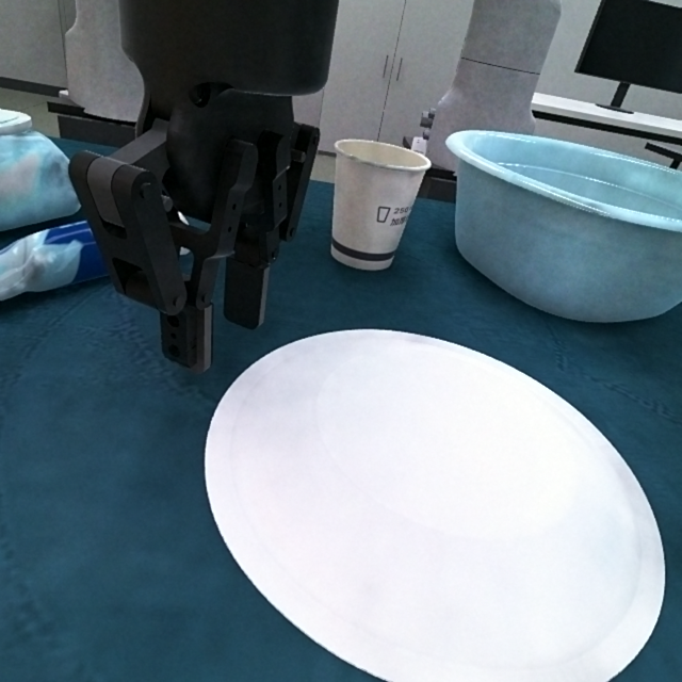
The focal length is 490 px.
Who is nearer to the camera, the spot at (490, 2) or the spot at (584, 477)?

The spot at (584, 477).

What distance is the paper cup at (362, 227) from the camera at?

About 37.2 cm.

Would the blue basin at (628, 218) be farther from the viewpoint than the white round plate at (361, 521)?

Yes.

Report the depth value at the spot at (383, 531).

About 17.6 cm.

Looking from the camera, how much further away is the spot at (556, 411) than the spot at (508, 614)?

About 10.0 cm.

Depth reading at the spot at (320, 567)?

About 17.1 cm.

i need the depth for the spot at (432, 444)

About 21.2 cm.

